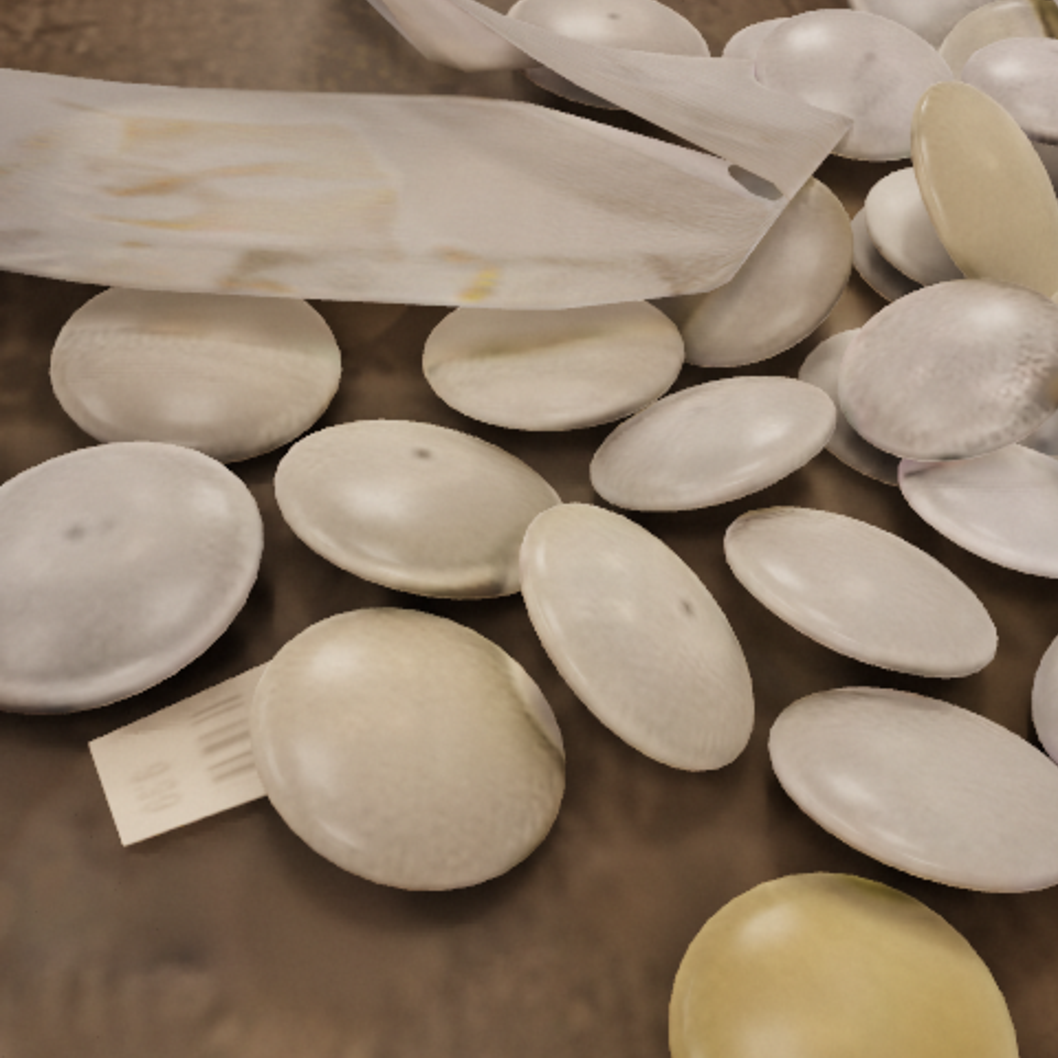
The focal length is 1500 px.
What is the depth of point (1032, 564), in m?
0.216
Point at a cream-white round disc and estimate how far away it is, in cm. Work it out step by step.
Position in the image: (456, 773)
Edge pixels: (250, 748), (562, 748)
Span in the image = 562 − 250 = 312 px
Actual span ≈ 3.9 cm
Depth = focal length × actual span ÷ span in the image = 1500 × 3.9 ÷ 312 = 18.8 cm
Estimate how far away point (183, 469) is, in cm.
20.3
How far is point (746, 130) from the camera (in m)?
0.260
